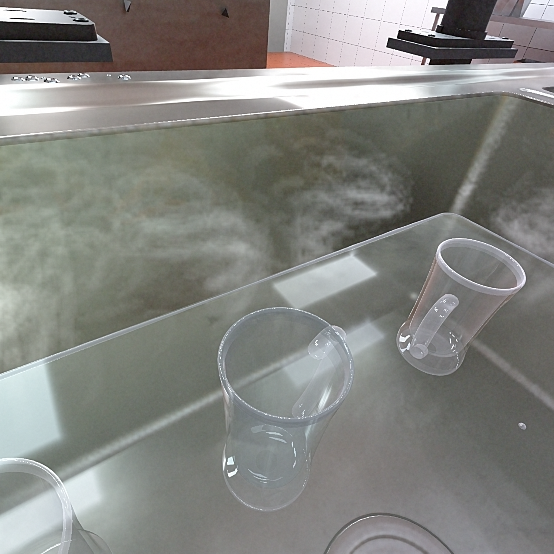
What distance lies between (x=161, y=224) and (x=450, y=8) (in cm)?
54.1

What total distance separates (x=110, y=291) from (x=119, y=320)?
0.024m

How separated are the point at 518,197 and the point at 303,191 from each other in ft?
0.734

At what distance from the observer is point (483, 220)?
1.170ft

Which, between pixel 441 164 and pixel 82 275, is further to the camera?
pixel 441 164

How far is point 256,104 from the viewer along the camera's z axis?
0.197m

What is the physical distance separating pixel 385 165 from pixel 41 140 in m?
0.226

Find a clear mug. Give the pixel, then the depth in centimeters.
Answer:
(310,423), 16.8 centimeters

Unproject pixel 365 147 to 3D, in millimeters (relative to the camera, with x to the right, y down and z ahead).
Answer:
(63, -92, 247)

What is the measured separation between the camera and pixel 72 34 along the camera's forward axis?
245 mm

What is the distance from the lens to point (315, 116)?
0.207 m

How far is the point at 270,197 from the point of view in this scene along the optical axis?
0.224m

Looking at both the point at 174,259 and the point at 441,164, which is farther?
the point at 441,164

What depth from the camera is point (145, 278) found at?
0.206 metres

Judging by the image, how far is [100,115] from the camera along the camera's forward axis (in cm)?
15.9

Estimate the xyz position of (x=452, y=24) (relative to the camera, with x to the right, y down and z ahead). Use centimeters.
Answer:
(24.4, -35.0, 48.4)

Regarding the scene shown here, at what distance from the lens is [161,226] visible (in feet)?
0.629

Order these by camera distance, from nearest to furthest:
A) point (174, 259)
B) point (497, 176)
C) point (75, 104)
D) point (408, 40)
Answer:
1. point (75, 104)
2. point (174, 259)
3. point (497, 176)
4. point (408, 40)
